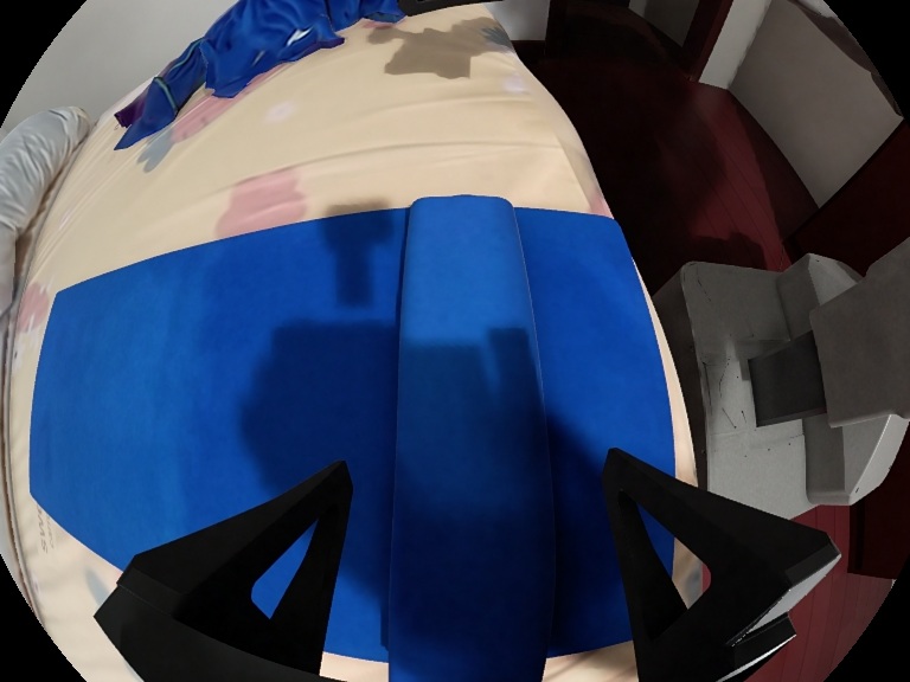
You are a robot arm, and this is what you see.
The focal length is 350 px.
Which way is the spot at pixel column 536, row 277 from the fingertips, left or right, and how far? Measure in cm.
Right: 4 centimetres.
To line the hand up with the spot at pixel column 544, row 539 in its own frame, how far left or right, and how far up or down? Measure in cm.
Right: 3 centimetres; down: 5 centimetres.
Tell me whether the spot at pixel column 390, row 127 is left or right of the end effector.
Left.
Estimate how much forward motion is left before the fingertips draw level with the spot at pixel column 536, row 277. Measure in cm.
Approximately 13 centimetres.
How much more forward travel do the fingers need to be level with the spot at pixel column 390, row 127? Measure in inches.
Approximately 10 inches.
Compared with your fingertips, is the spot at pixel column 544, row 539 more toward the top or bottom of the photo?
Bottom.
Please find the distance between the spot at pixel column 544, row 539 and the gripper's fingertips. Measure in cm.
Approximately 6 centimetres.
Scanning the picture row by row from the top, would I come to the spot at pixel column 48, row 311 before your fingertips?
Yes.
